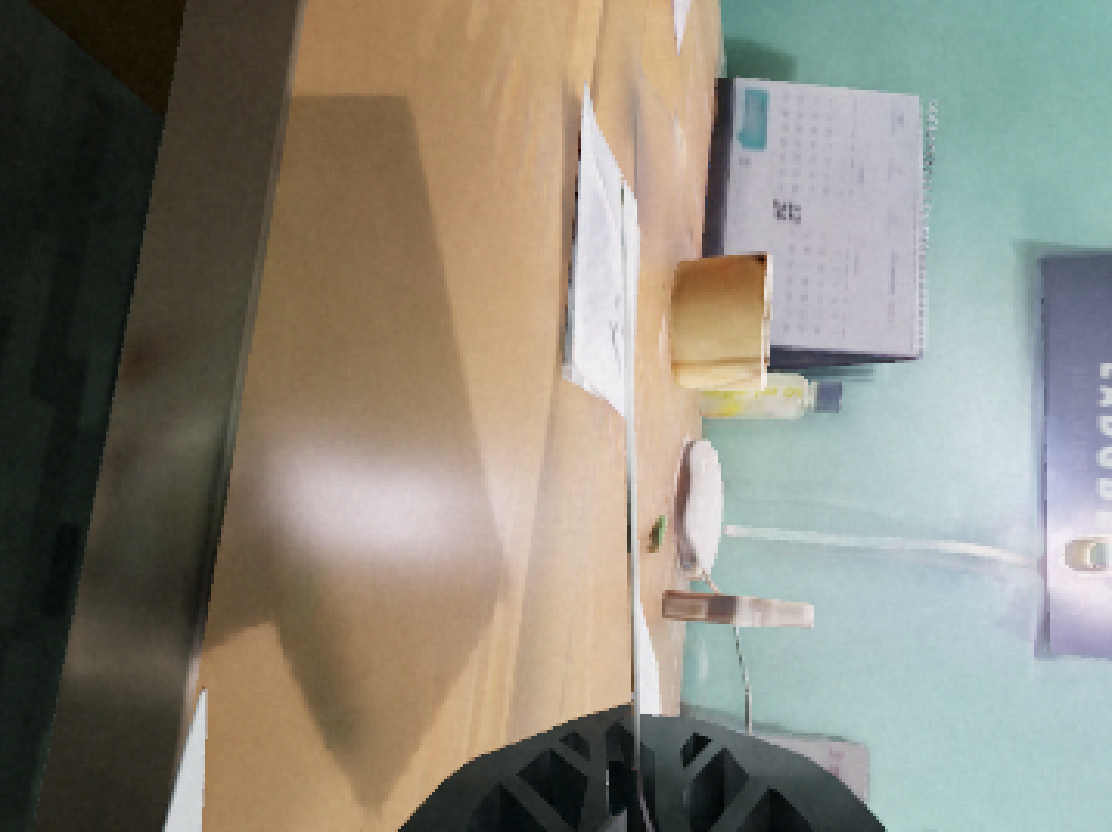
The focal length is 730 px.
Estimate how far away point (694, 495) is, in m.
0.564
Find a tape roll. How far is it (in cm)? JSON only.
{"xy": [706, 346], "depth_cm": 50.5}
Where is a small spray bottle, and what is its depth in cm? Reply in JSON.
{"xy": [731, 610], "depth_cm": 52.6}
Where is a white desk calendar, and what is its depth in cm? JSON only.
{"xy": [765, 178], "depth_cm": 63.6}
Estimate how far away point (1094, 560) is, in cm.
57.4
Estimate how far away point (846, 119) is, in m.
0.646
